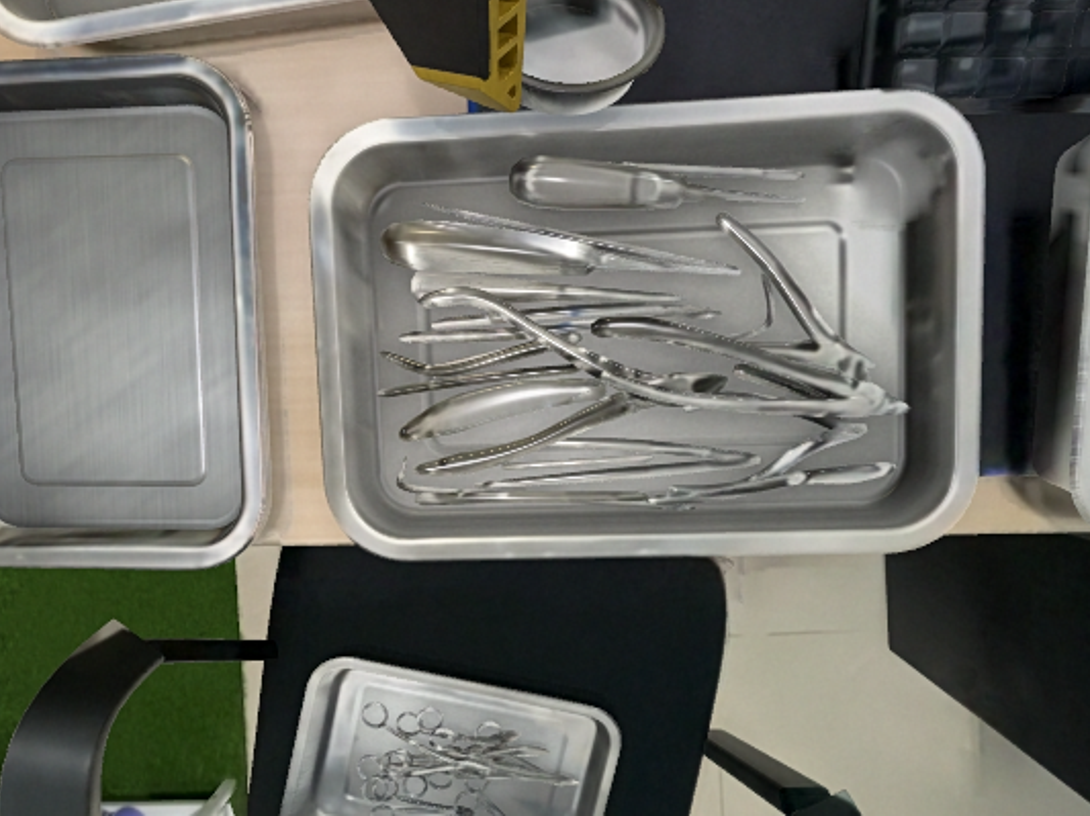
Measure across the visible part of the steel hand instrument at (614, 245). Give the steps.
Actual size ≈ 15.0 cm
Edges: (434, 209), (717, 267)
Size in pixels = √((717 − 434)² + (267 − 209)²) = 289 px
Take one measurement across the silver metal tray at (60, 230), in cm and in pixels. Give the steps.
Actual size ≈ 26.3 cm
Edges: (69, 57), (91, 568)
Size in pixels = √((91 − 69)² + (568 − 57)²) = 511 px
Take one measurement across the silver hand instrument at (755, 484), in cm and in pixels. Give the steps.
Actual size ≈ 13.0 cm
Edges: (646, 499), (895, 467)
Size in pixels = √((895 − 646)² + (499 − 467)²) = 251 px
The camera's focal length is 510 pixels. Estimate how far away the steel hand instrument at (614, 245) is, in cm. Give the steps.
Depth = focal length × actual size ÷ size in pixels = 510 × 15.0 ÷ 289 = 26.5 cm
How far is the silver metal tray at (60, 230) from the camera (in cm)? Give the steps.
Depth = focal length × actual size ÷ size in pixels = 510 × 26.3 ÷ 511 = 26.2 cm
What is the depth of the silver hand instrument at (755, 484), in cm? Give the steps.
Depth = focal length × actual size ÷ size in pixels = 510 × 13.0 ÷ 251 = 26.4 cm
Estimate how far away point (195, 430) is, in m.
0.279
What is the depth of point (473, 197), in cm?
26.8
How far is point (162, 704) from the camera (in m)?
1.099
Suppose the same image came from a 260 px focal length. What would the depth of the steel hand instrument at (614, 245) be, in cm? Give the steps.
Depth = focal length × actual size ÷ size in pixels = 260 × 15.0 ÷ 289 = 13.5 cm
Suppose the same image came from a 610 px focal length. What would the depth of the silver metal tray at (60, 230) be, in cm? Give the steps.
Depth = focal length × actual size ÷ size in pixels = 610 × 26.3 ÷ 511 = 31.4 cm
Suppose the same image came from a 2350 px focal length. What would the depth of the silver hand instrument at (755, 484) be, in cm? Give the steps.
Depth = focal length × actual size ÷ size in pixels = 2350 × 13.0 ÷ 251 = 121.7 cm
